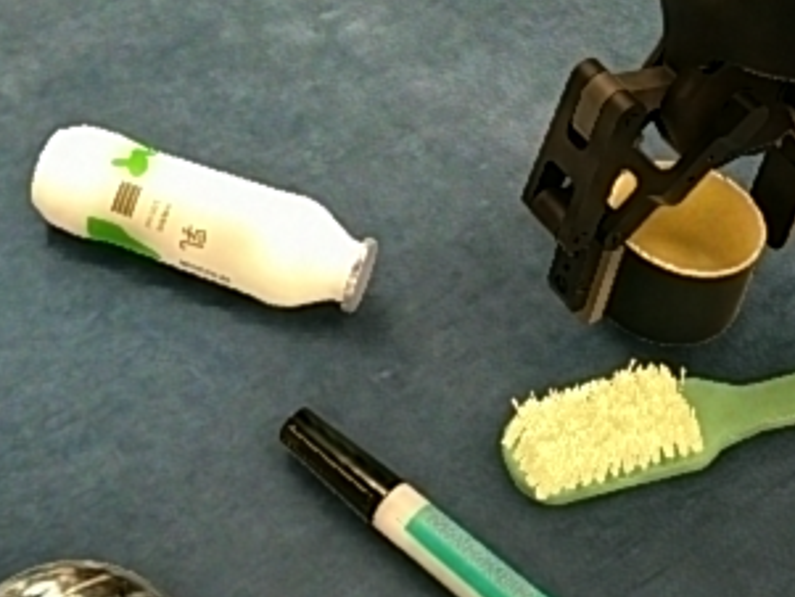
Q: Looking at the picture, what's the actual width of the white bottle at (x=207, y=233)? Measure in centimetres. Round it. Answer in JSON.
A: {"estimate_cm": 4}
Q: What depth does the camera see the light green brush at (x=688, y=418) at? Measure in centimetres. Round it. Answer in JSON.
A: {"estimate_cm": 56}
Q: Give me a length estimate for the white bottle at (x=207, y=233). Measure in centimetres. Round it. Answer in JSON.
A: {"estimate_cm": 11}
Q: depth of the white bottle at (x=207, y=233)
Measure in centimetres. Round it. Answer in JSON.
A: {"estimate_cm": 58}
